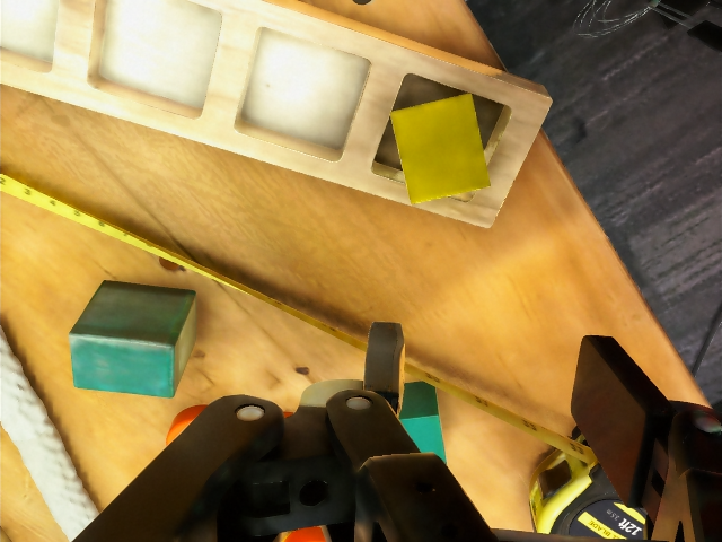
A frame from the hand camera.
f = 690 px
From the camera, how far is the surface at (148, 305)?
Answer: 279 millimetres
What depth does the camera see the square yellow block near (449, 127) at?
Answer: 231 millimetres
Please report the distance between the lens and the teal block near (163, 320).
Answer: 272 millimetres
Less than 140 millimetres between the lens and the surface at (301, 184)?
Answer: No
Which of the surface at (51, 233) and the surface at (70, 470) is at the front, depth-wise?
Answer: The surface at (51, 233)
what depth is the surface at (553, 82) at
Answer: 1108 millimetres
